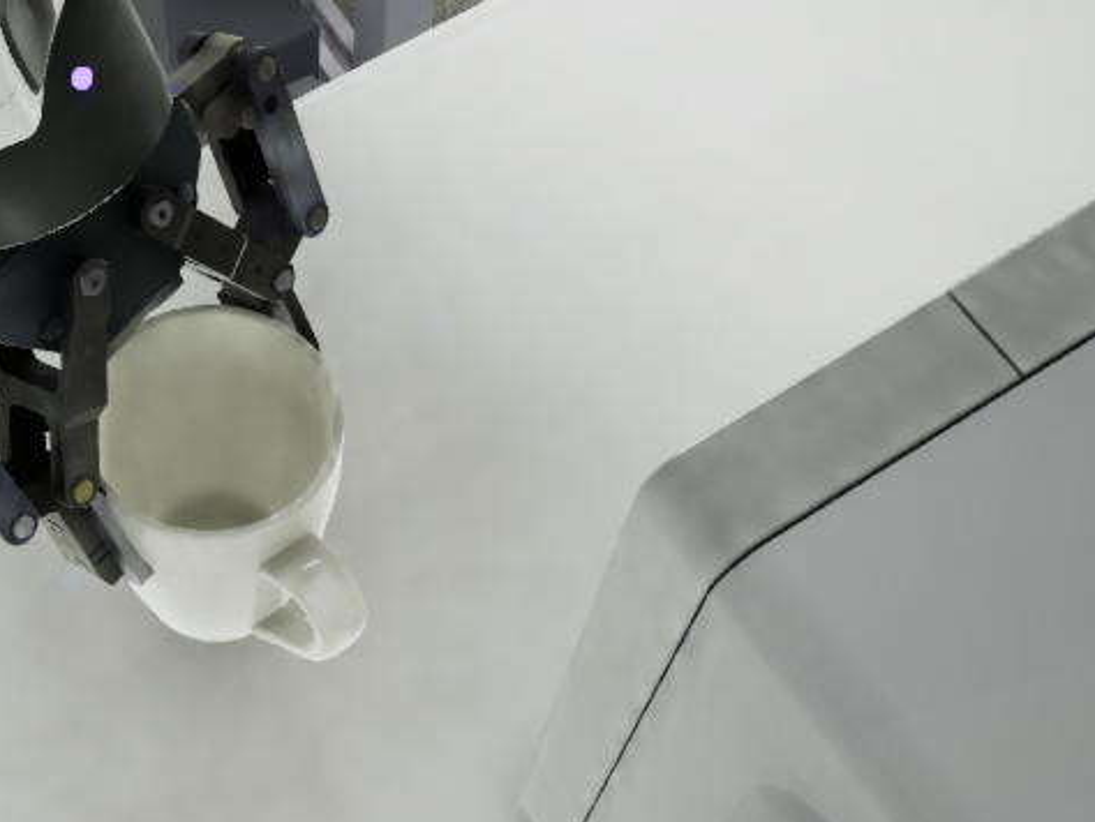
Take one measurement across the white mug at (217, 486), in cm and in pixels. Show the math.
True size ≈ 6.1 cm
Opposite edges: (106, 499), (339, 473)
Apparent size = √((339 - 106)² + (499 - 473)²) = 234 px
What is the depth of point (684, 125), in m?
0.724
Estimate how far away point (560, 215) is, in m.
0.706
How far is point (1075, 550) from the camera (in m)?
0.376
